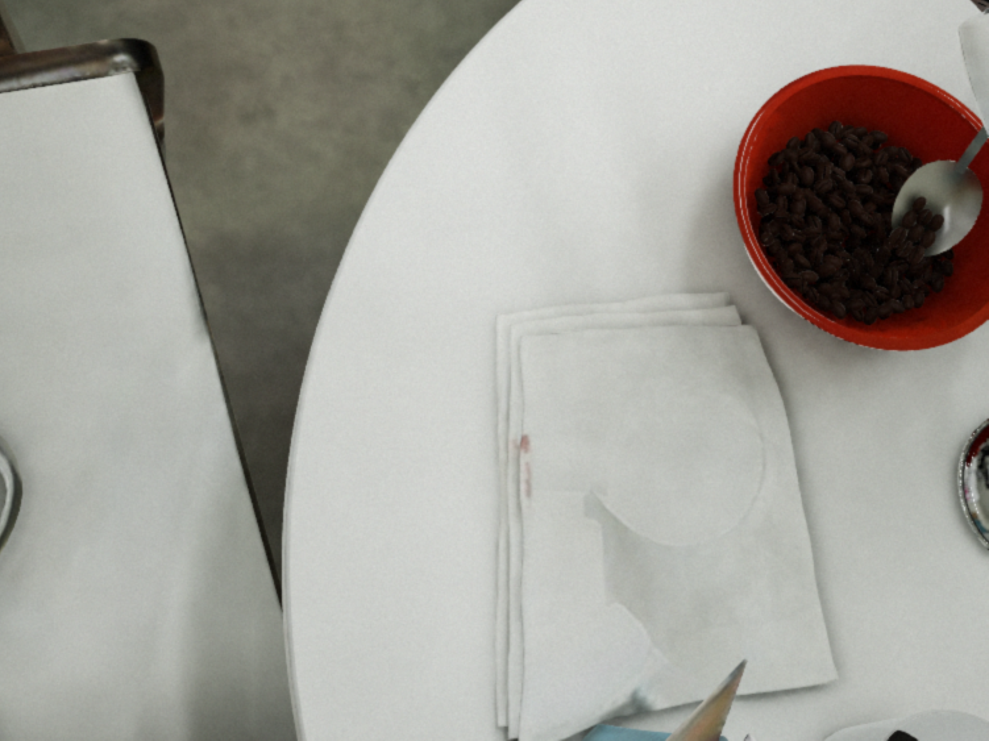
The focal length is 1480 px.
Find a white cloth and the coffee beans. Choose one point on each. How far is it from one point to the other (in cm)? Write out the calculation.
White cloth: at (641, 492), depth ≈ 78.2 cm
Coffee beans: at (790, 225), depth ≈ 82.4 cm
Offset in the image plane ≈ 16.9 cm
Depth offset = 82.4 - 78.2 = 4.2 cm
Distance = √(offset in the image plane² + depth offset²) = √(16.9² + 4.2²) = 17.4 cm
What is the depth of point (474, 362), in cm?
80.6
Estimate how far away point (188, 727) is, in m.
0.870
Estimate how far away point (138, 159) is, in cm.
97.0
